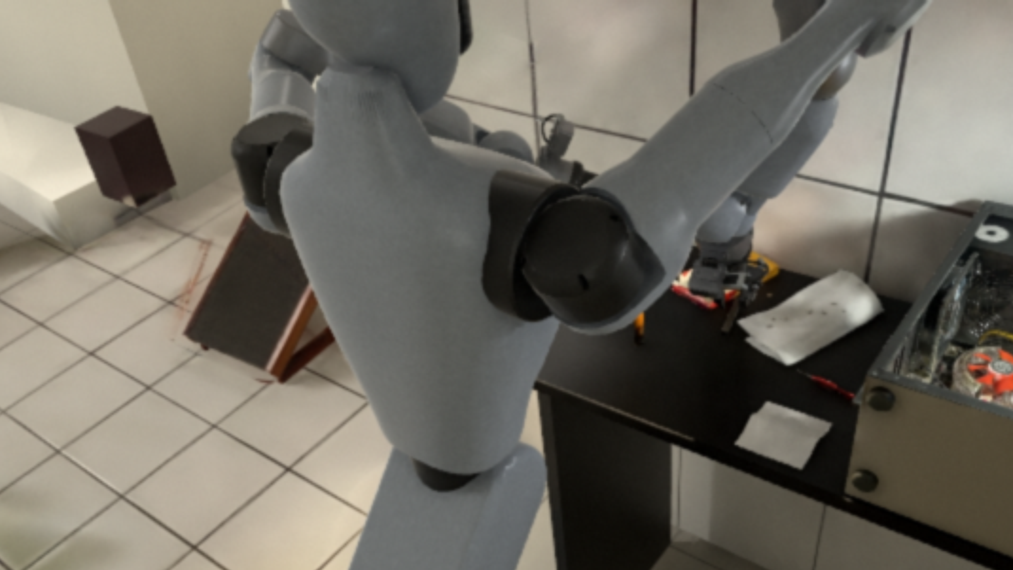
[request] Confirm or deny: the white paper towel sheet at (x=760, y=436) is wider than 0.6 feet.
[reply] no
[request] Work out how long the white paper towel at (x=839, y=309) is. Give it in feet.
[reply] 0.6
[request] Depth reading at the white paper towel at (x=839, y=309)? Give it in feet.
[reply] 4.6
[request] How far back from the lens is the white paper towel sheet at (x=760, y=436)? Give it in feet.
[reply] 4.1
